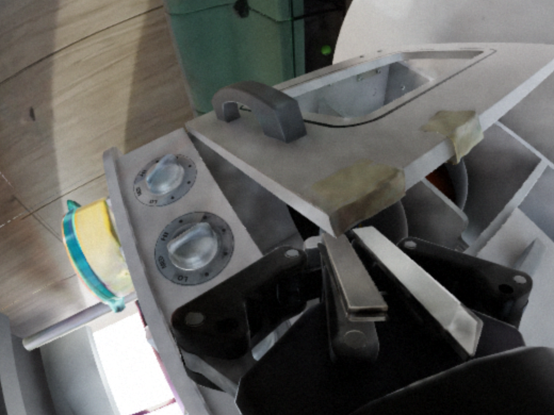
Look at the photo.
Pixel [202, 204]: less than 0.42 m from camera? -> yep
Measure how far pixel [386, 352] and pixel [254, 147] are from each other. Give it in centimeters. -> 11.4 cm
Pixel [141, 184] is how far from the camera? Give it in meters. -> 0.247 m
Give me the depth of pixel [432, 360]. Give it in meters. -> 0.065 m
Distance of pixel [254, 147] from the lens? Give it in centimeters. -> 15.2 cm
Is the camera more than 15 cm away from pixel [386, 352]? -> nope
